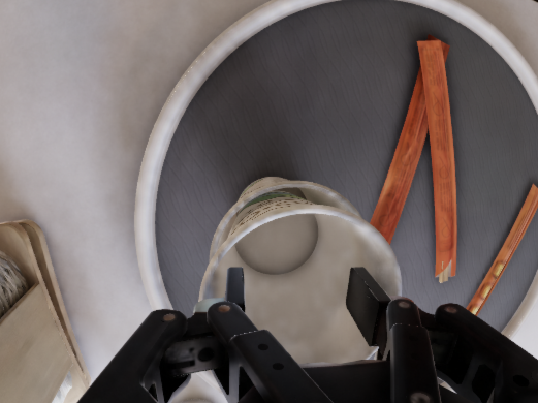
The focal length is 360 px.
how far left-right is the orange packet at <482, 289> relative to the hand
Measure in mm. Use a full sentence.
Relative to the jaws, the side-to-side position of the orange packet at <482, 289> is 234 mm to the right.
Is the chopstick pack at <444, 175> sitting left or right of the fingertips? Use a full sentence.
The chopstick pack at <444, 175> is positioned to the gripper's right.
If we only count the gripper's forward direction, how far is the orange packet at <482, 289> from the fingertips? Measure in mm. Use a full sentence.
Along where the gripper points, the separation between its tips and the orange packet at <482, 289> is 125 mm.
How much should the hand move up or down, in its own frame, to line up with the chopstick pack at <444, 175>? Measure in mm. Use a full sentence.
The gripper's vertical error to the chopstick pack at <444, 175>, expressed in its own frame, is 40 mm up.
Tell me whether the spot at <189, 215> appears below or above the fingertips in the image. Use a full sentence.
In the image, the spot at <189, 215> is above the fingertips.
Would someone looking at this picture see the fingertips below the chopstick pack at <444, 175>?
Yes.
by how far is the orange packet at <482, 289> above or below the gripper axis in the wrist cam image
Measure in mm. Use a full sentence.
In the end effector frame, the vertical misalignment between the approach axis and the orange packet at <482, 289> is 78 mm down.
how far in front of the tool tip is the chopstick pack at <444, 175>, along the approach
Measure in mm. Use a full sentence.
The axial distance from the jaws to the chopstick pack at <444, 175> is 120 mm.
